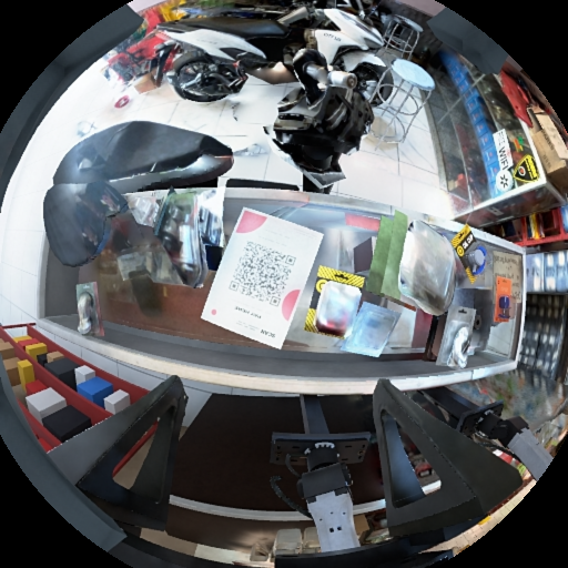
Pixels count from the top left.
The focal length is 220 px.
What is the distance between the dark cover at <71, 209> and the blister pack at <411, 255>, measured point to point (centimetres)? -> 74.8 centimetres
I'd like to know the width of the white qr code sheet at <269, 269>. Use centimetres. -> 15.7 centimetres
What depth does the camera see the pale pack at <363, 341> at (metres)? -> 0.365 metres
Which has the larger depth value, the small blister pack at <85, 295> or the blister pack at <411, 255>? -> the small blister pack
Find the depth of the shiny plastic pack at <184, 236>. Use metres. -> 0.342 metres
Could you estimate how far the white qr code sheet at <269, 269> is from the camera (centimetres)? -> 38.8 centimetres
